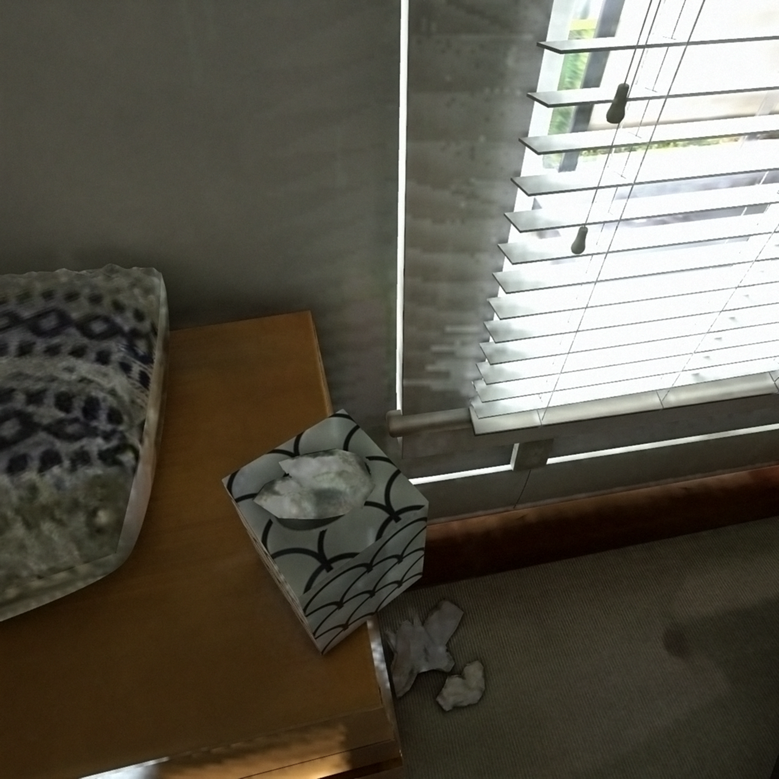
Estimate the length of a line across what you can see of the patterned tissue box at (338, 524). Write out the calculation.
Real size ≈ 12.8 cm
Endpoints: (267, 570), (409, 481)
Size in the image = √((409 - 267)² + (570 - 481)²) = 168 px
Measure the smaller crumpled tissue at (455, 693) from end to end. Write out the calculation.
Real size ≈ 10.8 cm
Endpoints: (440, 704), (483, 675)
Size in the image = √((483 - 440)² + (704 - 675)²) = 52 px
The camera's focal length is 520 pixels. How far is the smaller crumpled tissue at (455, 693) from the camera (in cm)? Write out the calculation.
Depth = focal length · real size / size in the image = 520 · 10.8 / 52 = 108.0 cm
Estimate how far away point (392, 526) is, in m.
0.353
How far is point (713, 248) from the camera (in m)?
0.716
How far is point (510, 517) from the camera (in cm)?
137.1
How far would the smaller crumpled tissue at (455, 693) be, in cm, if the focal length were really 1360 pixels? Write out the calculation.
Depth = focal length · real size / size in the image = 1360 · 10.8 / 52 = 282.5 cm
